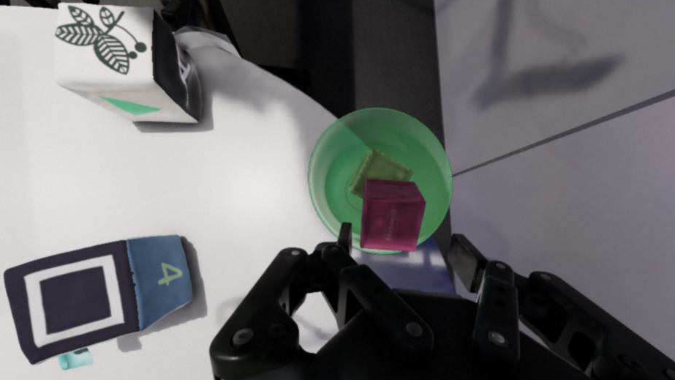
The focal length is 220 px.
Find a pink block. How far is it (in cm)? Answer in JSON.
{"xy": [405, 211], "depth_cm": 20.2}
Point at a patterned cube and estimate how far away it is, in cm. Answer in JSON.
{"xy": [107, 54], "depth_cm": 19.7}
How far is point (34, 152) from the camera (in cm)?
24.6
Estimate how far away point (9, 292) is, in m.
0.166
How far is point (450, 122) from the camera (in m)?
1.120
